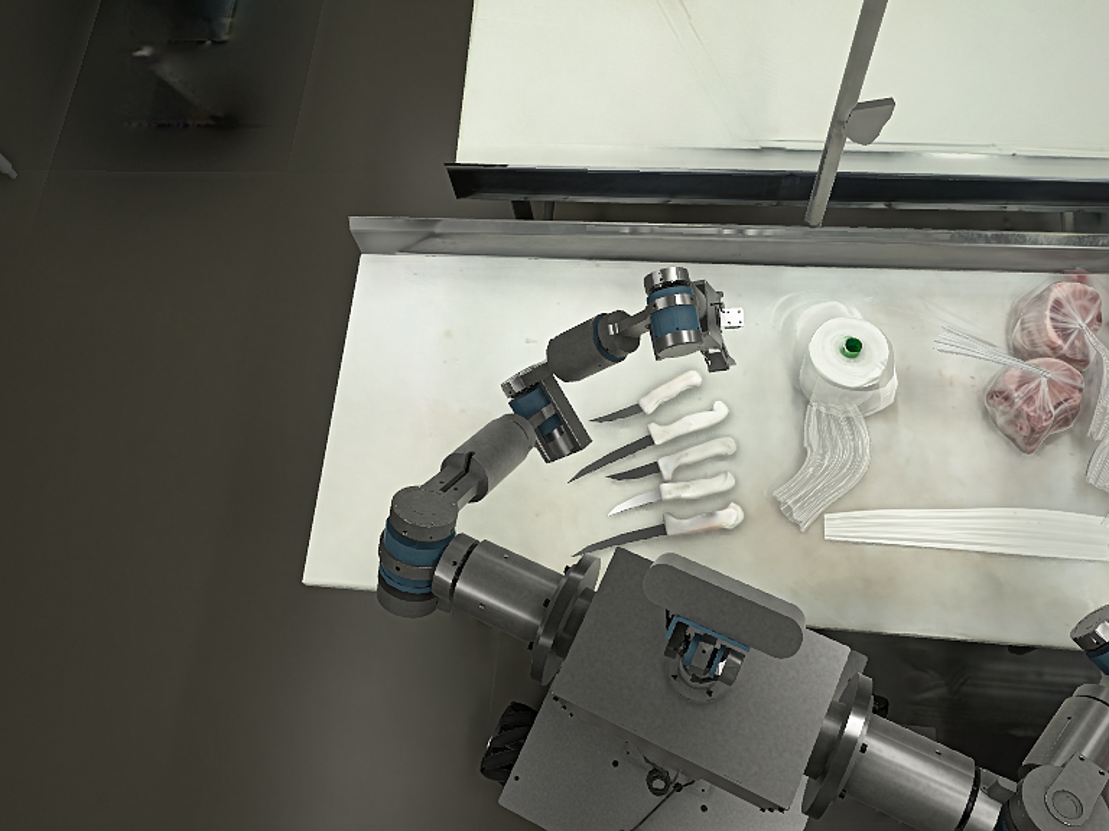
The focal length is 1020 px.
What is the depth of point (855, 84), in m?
1.393
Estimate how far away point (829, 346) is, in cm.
165.5
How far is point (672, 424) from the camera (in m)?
1.745
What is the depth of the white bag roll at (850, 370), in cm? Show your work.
Actual span ~ 15.5 cm
Edge pixels: (839, 412), (865, 320)
Span in pixels = sqrt((865 - 839)**2 + (412 - 320)**2) = 96 px
Depth = focal length * actual span / span in pixels = 1020 * 15.5 / 96 = 164.7 cm
